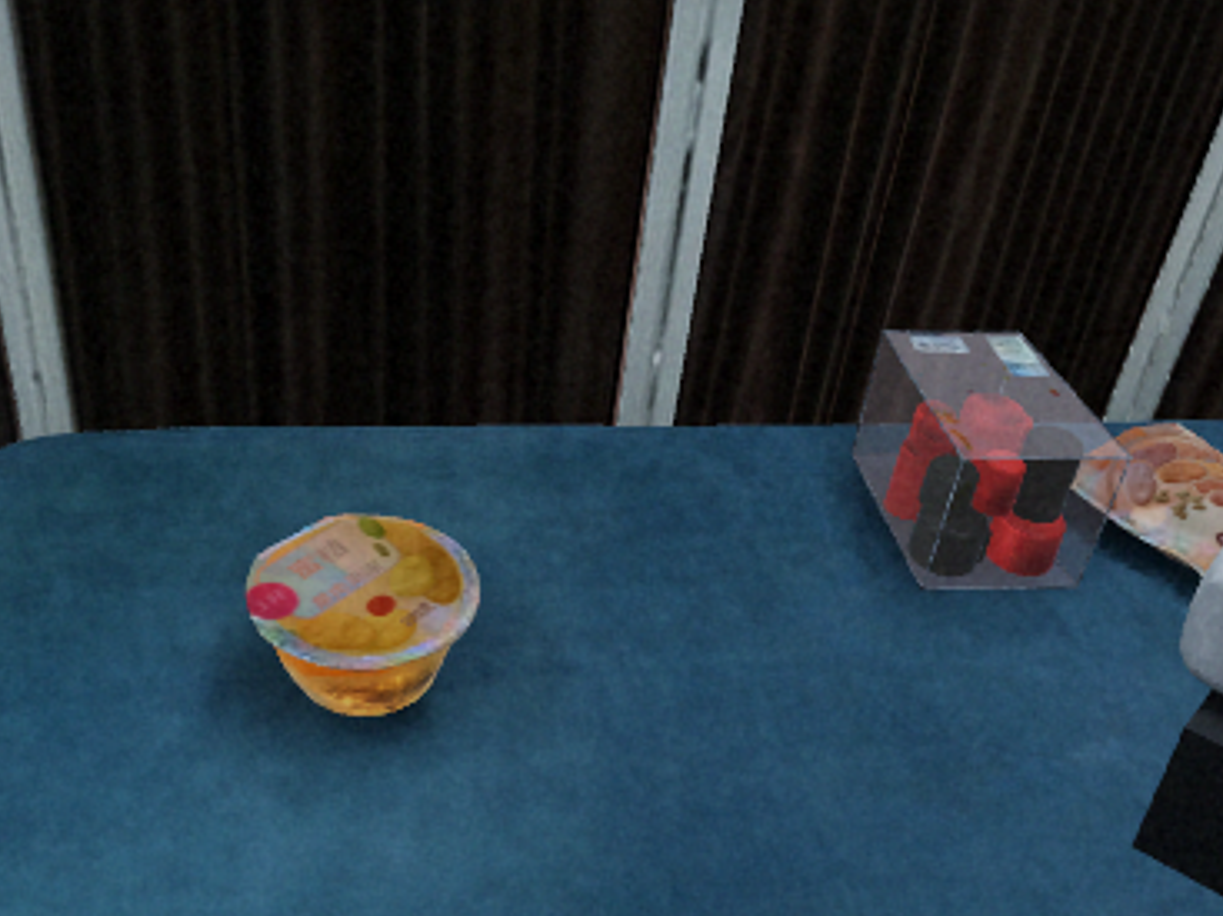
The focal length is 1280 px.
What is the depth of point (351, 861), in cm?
46.5
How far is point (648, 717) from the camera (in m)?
0.54
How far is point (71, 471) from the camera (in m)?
0.62
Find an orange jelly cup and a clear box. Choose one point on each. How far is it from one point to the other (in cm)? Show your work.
Orange jelly cup: at (404, 581), depth ≈ 52.0 cm
Clear box: at (974, 418), depth ≈ 60.7 cm
Gap in the image plane ≈ 26.4 cm
Depth gap = 60.7 - 52.0 = 8.7 cm
Distance = √(gap in the image plane² + depth gap²) = √(26.4² + 8.7²) = 27.8 cm
